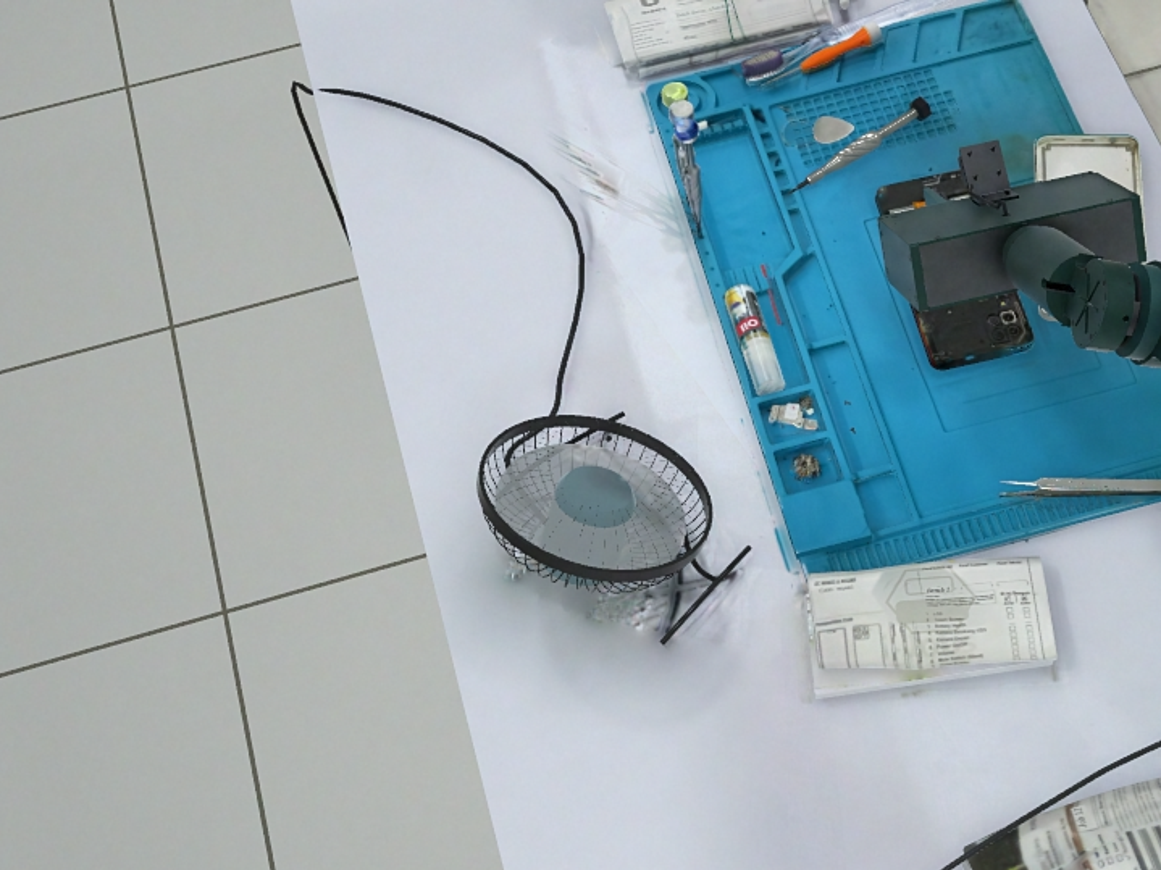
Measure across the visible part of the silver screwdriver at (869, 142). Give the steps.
Actual size: about 11.1 cm
Edge pixels: (809, 185), (928, 103)
Apparent size = sqrt((928 - 809)^2 + (185 - 103)^2) = 145 px
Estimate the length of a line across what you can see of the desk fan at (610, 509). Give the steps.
Actual size: about 11.8 cm
Edge pixels: (559, 579), (661, 440)
Apparent size = sqrt((661 - 559)^2 + (579 - 440)^2) = 172 px
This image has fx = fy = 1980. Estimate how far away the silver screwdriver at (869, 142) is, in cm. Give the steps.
Depth = focal length * actual size / apparent size = 1980 * 11.1 / 145 = 151.6 cm
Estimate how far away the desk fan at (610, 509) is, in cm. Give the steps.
Depth = focal length * actual size / apparent size = 1980 * 11.8 / 172 = 135.8 cm
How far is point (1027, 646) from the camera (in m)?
1.253
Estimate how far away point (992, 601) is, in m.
1.271
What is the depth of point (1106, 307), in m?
1.081
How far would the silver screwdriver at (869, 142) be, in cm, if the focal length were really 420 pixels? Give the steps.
Depth = focal length * actual size / apparent size = 420 * 11.1 / 145 = 32.2 cm
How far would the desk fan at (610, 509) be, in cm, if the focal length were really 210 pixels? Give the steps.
Depth = focal length * actual size / apparent size = 210 * 11.8 / 172 = 14.4 cm
